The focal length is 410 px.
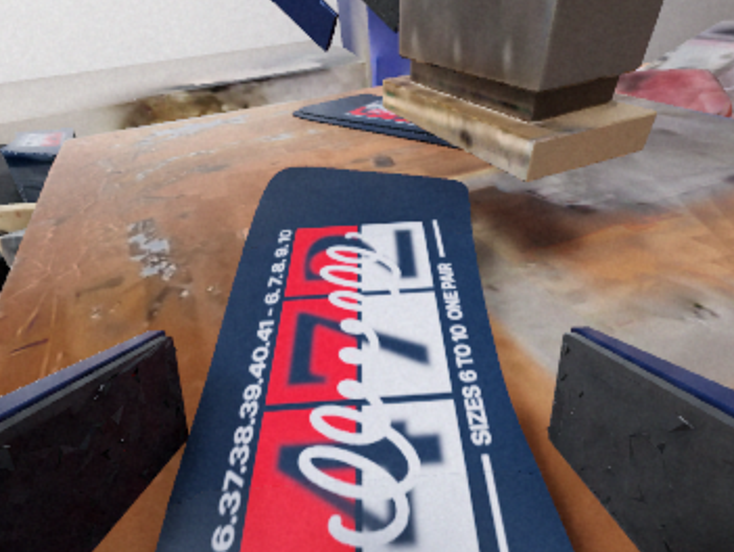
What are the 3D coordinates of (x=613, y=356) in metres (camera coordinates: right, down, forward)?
(0.042, 0.015, 0.069)

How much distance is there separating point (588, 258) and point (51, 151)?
2.969ft

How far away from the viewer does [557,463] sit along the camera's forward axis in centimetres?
10.5

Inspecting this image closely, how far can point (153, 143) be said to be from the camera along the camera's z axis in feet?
1.267

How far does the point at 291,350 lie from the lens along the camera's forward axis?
10.8 cm

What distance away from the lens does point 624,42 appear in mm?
150

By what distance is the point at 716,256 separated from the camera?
0.190 m

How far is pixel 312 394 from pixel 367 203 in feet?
0.304

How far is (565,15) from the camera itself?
134 millimetres

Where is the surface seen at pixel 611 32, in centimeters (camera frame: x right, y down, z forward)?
(7.3, -6.9, 14.6)

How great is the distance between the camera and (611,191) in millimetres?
252

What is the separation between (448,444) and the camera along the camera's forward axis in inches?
3.36

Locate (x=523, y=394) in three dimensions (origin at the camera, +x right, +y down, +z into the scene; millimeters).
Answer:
(50, 40, 127)

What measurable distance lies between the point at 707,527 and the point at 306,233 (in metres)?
0.132

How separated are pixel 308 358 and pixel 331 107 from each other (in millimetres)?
369

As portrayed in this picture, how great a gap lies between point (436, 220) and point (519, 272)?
0.054m

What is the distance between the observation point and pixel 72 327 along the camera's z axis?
166mm
